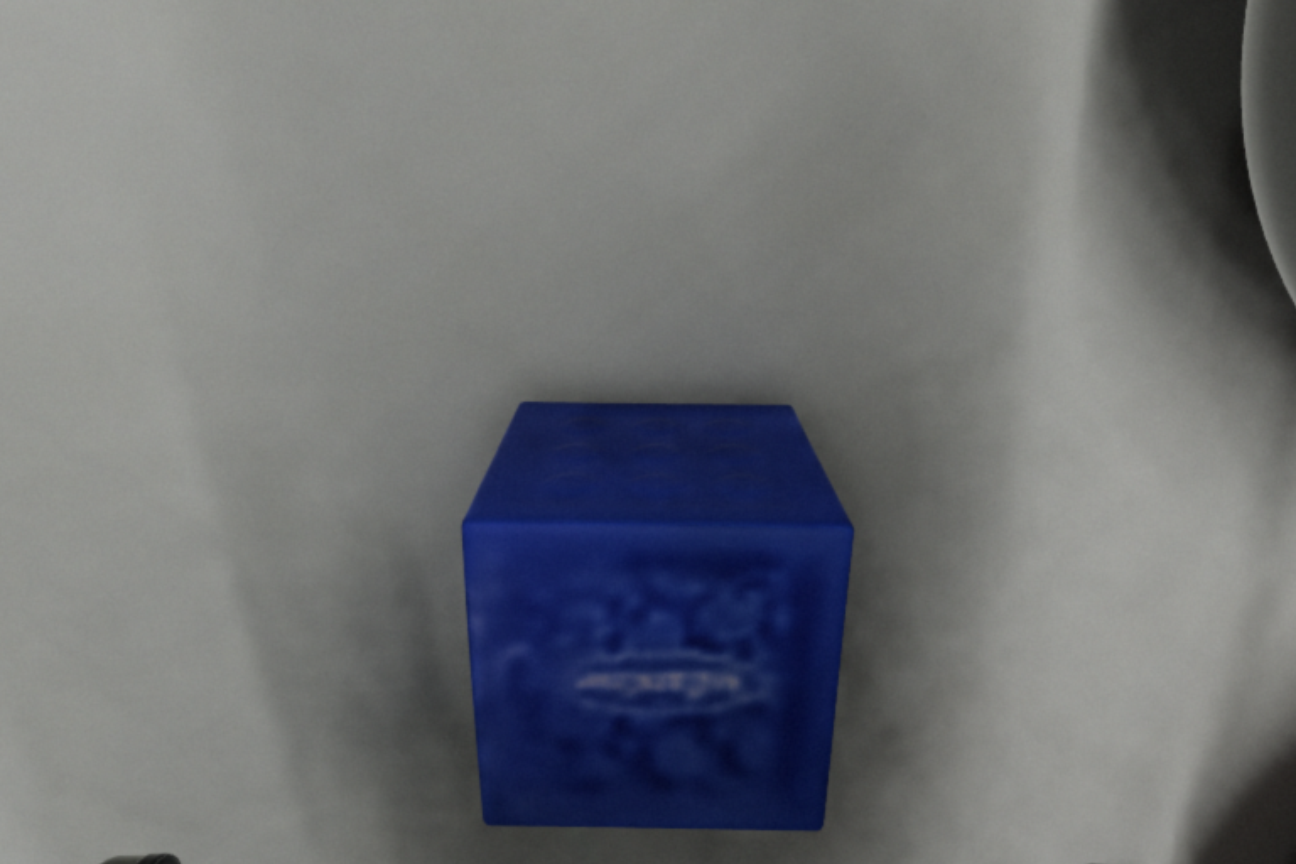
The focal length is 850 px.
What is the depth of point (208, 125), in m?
0.151
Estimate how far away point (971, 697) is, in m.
0.193
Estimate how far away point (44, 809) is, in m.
0.204
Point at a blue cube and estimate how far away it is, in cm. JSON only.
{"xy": [589, 680], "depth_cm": 12.6}
